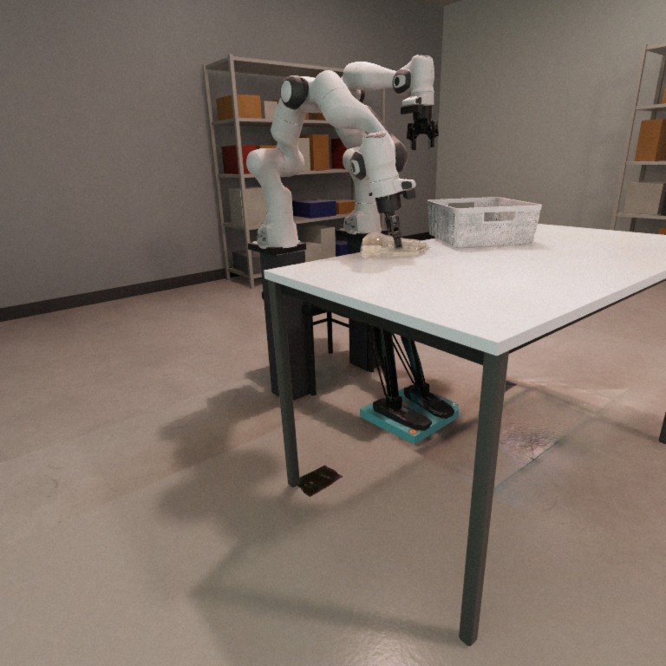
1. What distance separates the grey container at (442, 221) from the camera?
1.65m
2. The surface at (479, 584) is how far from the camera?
1.00m
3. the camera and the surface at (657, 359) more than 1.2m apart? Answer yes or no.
yes
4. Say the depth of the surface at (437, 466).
1.68m
